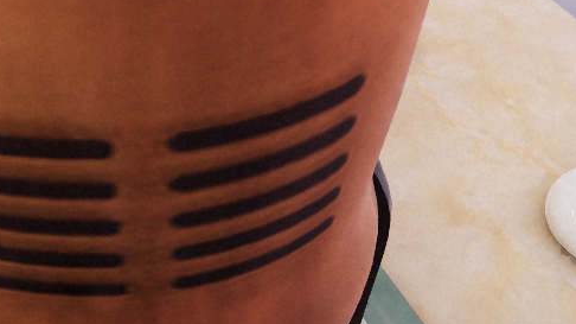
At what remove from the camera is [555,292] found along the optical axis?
309 millimetres

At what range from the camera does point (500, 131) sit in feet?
1.203

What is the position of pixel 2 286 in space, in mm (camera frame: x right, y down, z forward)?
(-18, 8, 44)

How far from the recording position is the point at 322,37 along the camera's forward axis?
0.035 m

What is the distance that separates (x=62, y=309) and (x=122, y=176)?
1.4 cm

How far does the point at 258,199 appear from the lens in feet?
0.138

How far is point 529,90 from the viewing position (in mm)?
390

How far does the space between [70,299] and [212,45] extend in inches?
0.86

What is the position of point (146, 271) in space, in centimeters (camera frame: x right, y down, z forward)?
(-0.9, 0.7, 4.4)

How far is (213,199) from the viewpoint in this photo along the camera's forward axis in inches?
1.59

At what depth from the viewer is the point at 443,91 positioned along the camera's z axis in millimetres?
379

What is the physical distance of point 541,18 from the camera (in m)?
0.434

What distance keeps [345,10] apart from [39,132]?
0.016 m

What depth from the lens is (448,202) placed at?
13.03 inches

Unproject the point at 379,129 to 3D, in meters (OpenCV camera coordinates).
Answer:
(0.006, -0.002, 0.048)
